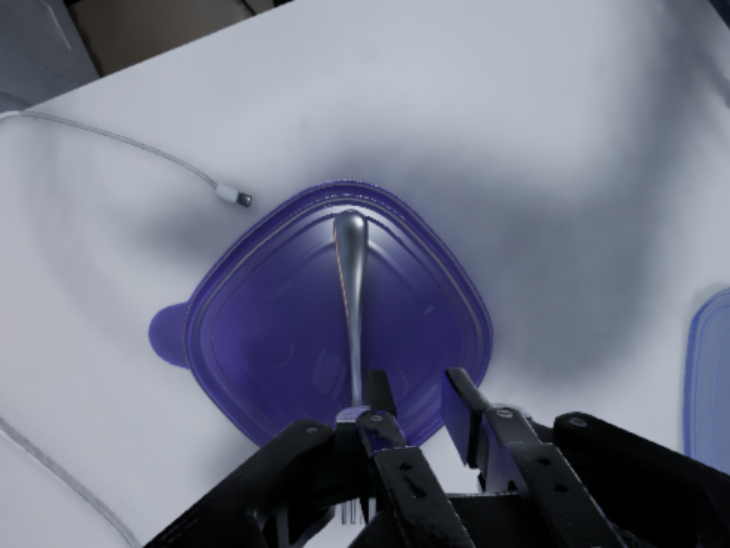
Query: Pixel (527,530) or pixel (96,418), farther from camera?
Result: pixel (96,418)
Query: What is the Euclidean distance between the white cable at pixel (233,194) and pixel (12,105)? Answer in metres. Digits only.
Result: 0.581
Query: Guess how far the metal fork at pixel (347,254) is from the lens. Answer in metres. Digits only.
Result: 0.254
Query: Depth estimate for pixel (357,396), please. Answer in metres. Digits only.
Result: 0.264
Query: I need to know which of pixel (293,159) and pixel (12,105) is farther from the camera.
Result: pixel (12,105)
